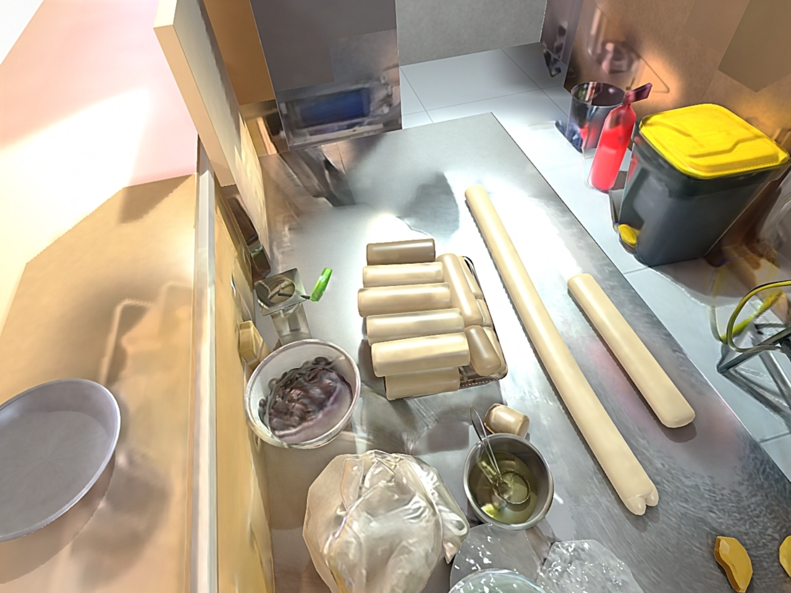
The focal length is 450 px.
To grasp the stacked dough roll at (414, 357), what opening width is needed? Tell me briefly. Answer: About 5.5 centimeters.
wondering how long the stacked dough roll at (414, 357) is
Tell me briefly. Answer: 15.9 centimeters or so.
How far away from the viewer does the long cream dough roll at (575, 384) sit? Answer in a sentence. Answer: I'd say 79.1 centimeters.
